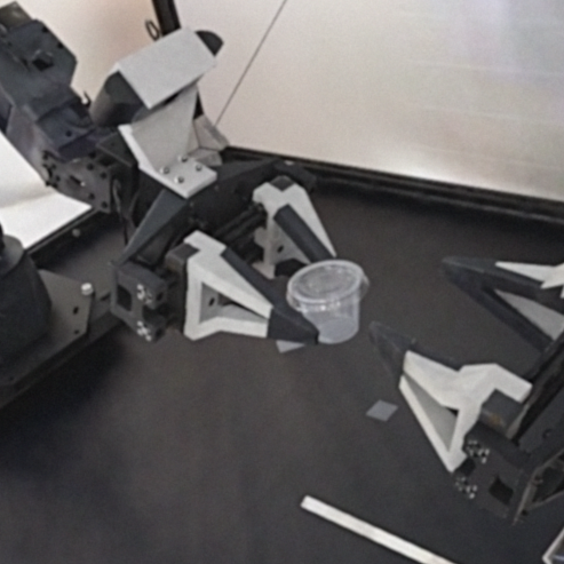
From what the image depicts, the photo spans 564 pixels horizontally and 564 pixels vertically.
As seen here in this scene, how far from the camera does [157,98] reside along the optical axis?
1.876ft

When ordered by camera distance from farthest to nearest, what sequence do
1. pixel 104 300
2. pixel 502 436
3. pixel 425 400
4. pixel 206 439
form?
pixel 104 300
pixel 206 439
pixel 425 400
pixel 502 436

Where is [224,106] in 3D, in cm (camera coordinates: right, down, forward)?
(-6.8, -20.9, 123.5)

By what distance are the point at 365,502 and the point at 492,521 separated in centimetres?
9.1

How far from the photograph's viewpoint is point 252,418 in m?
0.84

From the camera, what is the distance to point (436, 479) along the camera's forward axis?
2.401 feet

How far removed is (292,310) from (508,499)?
0.17 meters

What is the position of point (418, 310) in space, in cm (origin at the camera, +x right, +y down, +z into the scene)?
(12.1, 2.6, 91.9)

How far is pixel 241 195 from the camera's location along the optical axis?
2.220ft

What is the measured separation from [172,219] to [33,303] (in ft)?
1.17

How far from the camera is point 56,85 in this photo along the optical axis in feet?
2.28

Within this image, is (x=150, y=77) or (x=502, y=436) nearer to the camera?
(x=502, y=436)

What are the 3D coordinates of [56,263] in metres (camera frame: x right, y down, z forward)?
(-0.252, -0.020, 1.146)

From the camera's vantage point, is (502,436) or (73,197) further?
(73,197)

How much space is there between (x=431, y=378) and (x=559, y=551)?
14.1 centimetres

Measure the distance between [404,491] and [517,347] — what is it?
0.602 feet

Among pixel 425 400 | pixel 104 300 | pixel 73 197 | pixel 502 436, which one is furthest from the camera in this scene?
pixel 104 300

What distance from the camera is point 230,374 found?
894 mm

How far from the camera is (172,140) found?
626mm

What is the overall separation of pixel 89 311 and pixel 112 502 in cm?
23.4

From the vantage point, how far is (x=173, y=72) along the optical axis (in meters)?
0.58

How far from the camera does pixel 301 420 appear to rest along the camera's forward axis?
0.82m

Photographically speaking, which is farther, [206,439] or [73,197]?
[206,439]
